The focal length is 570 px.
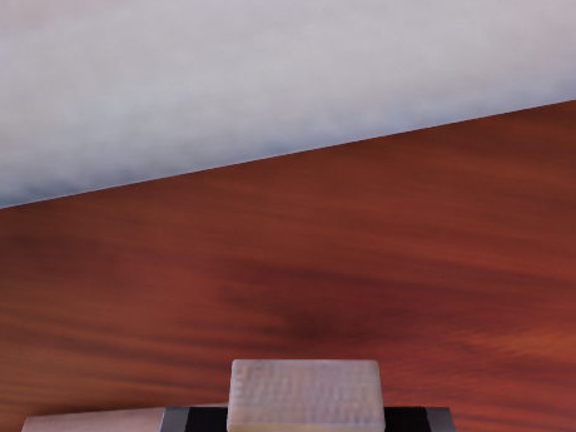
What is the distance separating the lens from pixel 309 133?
6.5cm

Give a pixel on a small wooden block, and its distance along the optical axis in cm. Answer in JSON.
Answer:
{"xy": [291, 428], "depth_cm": 10.2}

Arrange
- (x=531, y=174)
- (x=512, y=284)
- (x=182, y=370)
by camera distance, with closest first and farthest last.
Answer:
(x=531, y=174), (x=512, y=284), (x=182, y=370)

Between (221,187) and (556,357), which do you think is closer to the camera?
(221,187)

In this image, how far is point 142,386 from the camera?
152 millimetres

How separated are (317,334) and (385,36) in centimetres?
9.3

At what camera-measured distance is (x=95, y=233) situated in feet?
0.38

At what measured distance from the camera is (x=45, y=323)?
0.13m

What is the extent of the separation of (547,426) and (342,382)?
0.305ft

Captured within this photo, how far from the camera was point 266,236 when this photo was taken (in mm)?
114

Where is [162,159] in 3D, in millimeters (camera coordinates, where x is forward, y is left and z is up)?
(67, 15, 6)

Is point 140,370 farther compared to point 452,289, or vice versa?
point 140,370

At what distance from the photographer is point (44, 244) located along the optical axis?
0.12 m

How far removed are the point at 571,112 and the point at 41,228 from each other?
0.325ft

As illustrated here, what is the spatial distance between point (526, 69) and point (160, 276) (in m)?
0.09

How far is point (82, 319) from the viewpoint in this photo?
0.436 feet

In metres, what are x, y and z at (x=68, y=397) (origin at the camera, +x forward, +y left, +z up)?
(0.156, 0.061, -0.050)

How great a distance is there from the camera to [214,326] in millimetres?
134
